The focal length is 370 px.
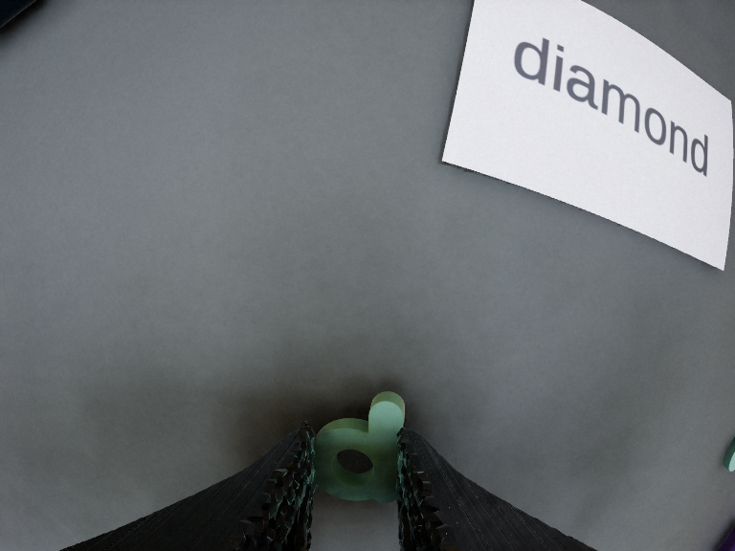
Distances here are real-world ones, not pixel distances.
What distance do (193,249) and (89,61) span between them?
0.282 feet

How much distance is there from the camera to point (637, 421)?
11.2 centimetres

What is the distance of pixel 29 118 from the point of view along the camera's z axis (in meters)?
0.091

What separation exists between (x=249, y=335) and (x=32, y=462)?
0.145 m

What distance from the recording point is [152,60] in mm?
92

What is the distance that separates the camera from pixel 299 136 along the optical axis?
0.097 m

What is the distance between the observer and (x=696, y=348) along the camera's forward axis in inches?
4.32

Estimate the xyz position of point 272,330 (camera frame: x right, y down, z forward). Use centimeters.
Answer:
(-2.7, 1.6, 10.3)

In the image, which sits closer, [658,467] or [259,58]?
[259,58]

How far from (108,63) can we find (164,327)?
9.5cm

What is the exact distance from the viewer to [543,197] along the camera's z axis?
0.331ft

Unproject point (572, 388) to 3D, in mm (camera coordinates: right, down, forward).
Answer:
(70, 39, 108)

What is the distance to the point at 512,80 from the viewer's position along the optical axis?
0.310 ft

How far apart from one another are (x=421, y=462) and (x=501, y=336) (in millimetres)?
53

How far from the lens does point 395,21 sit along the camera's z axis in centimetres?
9.3

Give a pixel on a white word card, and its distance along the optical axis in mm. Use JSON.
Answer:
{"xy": [561, 90], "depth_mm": 95}
